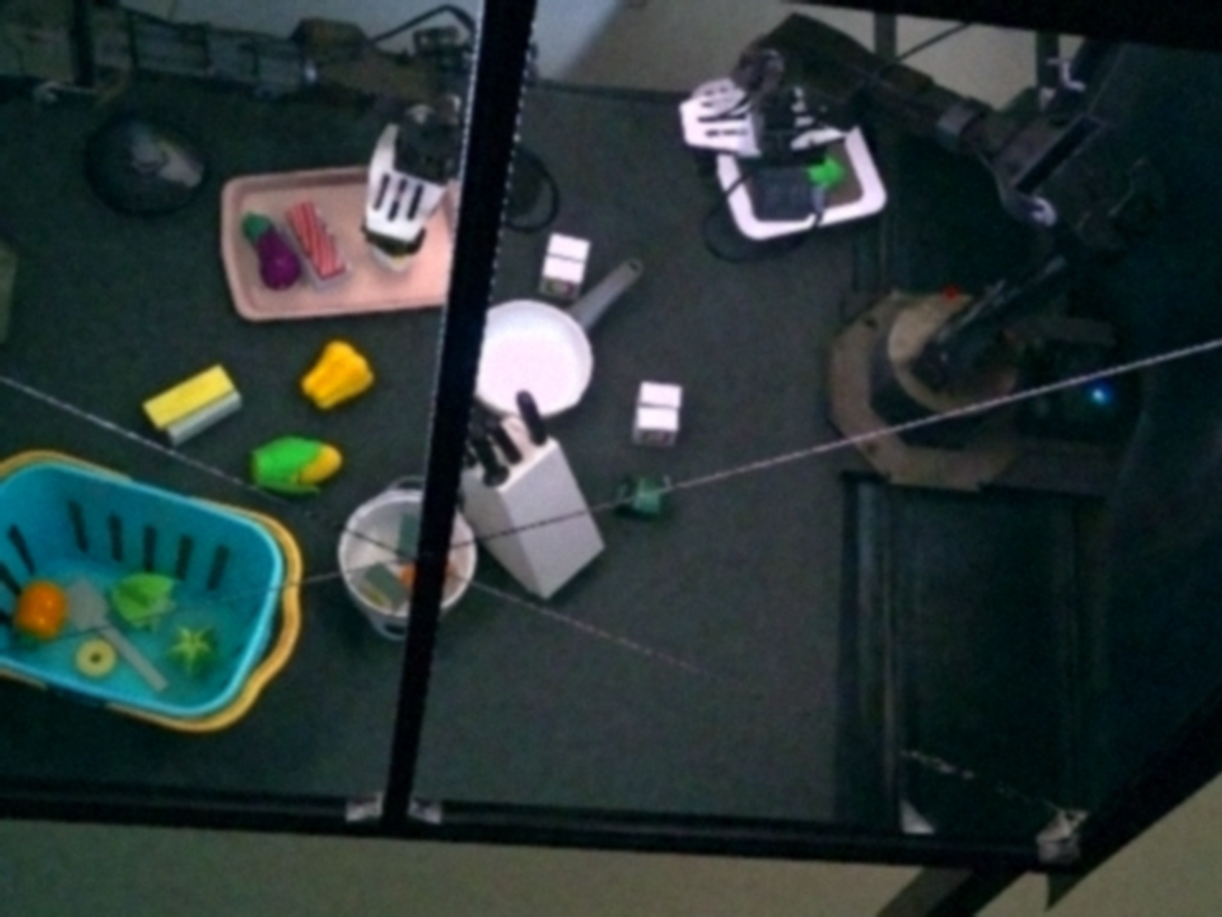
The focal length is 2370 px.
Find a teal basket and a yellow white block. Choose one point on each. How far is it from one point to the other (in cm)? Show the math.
Teal basket: pixel (47, 520), depth ≈ 199.3 cm
Yellow white block: pixel (199, 385), depth ≈ 209.4 cm
Difference across the image ≈ 15.5 cm
Depth difference = 209.4 − 199.3 = 10.1 cm
Total distance = √(difference across the image² + depth difference²) = √(15.5² + 10.1²) = 18.5 cm
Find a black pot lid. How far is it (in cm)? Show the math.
Pixel: (133, 151)
Edges: (79, 165), (211, 165)
Apparent size = 211 − 79 = 132 px
Actual size ≈ 11.8 cm
Distance = focal length × actual size / apparent size = 2370 × 11.8 / 132 = 211.9 cm
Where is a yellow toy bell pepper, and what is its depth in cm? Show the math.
Pixel: (342, 380)
Edges: (318, 406), (357, 354)
Apparent size = √((357 − 318)² + (406 − 354)²) = 65 px
Actual size ≈ 5.8 cm
Distance = focal length × actual size / apparent size = 2370 × 5.8 / 65 = 211.5 cm
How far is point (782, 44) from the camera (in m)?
1.965
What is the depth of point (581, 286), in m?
2.245
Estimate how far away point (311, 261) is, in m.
2.163
